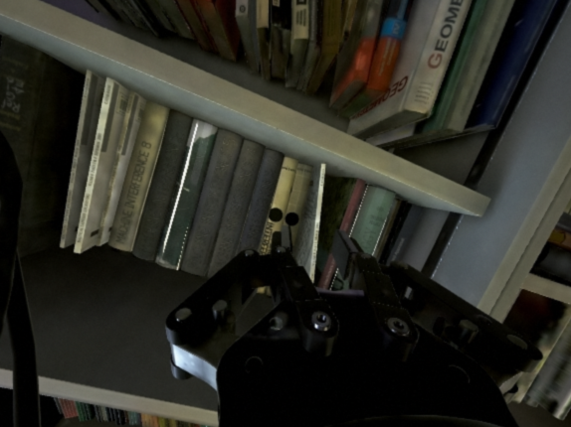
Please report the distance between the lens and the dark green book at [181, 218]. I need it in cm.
around 34.5 cm
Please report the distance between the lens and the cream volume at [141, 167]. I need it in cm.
around 33.3 cm
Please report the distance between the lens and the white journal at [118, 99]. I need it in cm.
around 28.4 cm
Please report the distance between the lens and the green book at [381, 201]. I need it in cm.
around 30.1 cm
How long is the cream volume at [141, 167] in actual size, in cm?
around 24.9 cm
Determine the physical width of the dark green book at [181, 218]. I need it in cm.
around 4.3 cm
